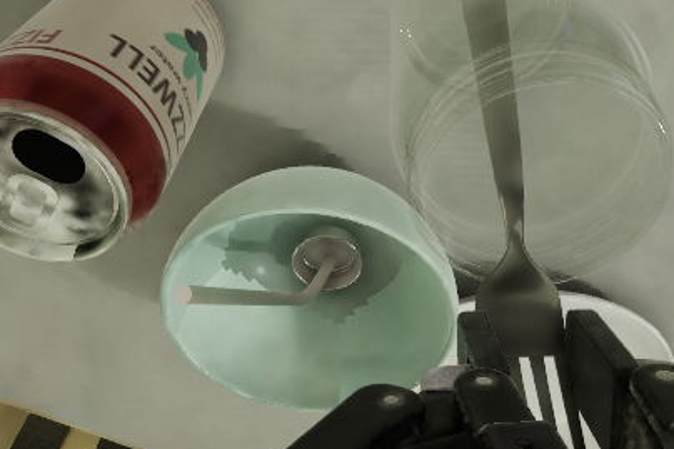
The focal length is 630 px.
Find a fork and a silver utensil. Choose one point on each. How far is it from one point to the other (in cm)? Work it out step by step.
Fork: pixel (533, 326), depth ≈ 16.9 cm
Silver utensil: pixel (322, 247), depth ≈ 34.5 cm
Gap across the image ≈ 7.4 cm
Depth gap = 34.5 − 16.9 = 17.6 cm
Distance = √(gap across the image² + depth gap²) = √(7.4² + 17.6²) = 19.1 cm
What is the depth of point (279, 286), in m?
0.357
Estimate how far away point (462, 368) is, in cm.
13.9
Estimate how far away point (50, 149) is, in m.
0.176
